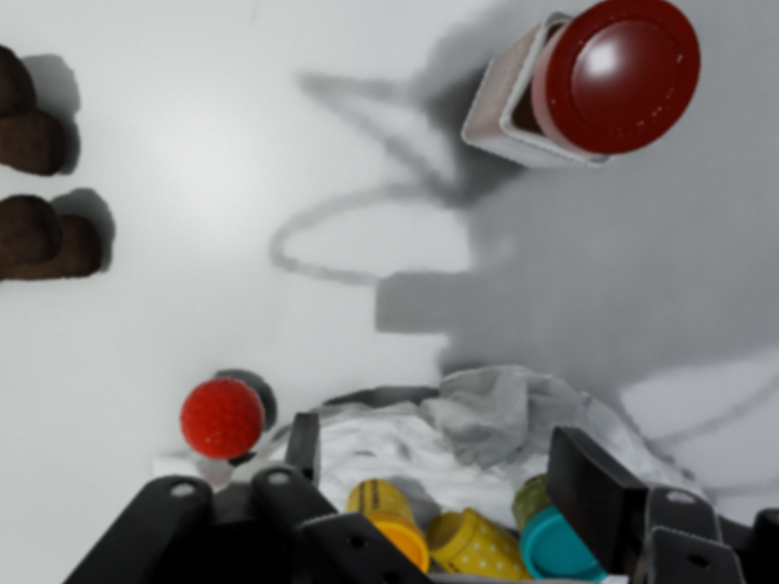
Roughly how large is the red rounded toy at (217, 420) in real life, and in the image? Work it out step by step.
Actual span ~ 4.6 cm
Edge pixels: (184, 437), (261, 399)
Apparent span = sqrt((261 - 184)**2 + (437 - 399)**2) = 86 px
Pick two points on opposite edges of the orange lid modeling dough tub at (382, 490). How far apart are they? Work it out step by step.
Actual span ~ 3.5 cm
Edge pixels: (348, 493), (407, 502)
Apparent span = sqrt((407 - 348)**2 + (502 - 493)**2) = 60 px
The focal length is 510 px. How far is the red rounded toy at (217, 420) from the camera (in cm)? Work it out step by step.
Depth = focal length * actual span / apparent span = 510 * 4.6 / 86 = 27.3 cm
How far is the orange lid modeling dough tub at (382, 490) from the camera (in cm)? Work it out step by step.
Depth = focal length * actual span / apparent span = 510 * 3.5 / 60 = 29.8 cm
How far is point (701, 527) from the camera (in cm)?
9.4
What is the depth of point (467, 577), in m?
0.083
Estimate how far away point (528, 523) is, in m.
0.266
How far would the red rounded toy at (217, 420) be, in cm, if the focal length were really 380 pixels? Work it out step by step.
Depth = focal length * actual span / apparent span = 380 * 4.6 / 86 = 20.3 cm
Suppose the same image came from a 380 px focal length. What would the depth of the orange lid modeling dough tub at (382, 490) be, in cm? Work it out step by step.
Depth = focal length * actual span / apparent span = 380 * 3.5 / 60 = 22.2 cm
